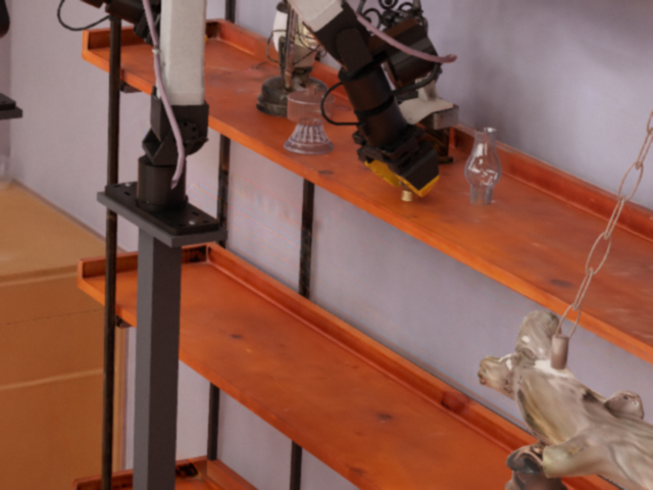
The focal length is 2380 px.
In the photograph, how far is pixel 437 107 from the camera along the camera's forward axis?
3122 mm

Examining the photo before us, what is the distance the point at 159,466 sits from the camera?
3.156 meters

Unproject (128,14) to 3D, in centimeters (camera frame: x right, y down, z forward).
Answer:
(-28.4, -33.0, 340.4)

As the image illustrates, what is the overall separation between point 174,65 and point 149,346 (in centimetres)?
37.7

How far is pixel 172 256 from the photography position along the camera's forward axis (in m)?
3.069

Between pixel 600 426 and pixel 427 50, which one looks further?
pixel 427 50

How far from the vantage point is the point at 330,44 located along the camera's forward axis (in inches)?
118.77

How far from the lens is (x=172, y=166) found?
3018mm

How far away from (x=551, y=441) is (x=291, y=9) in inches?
40.49

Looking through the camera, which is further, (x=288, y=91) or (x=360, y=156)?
(x=288, y=91)

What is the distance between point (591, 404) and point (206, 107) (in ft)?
2.196

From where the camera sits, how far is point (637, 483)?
2553mm

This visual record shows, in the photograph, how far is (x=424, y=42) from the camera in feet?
10.040

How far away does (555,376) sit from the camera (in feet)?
8.868

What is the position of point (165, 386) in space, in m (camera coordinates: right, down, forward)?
(-0.211, 0.186, 3.123)

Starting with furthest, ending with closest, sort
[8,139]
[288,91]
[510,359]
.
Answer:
[8,139] > [288,91] > [510,359]

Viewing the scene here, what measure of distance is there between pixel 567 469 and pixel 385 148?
0.640 meters
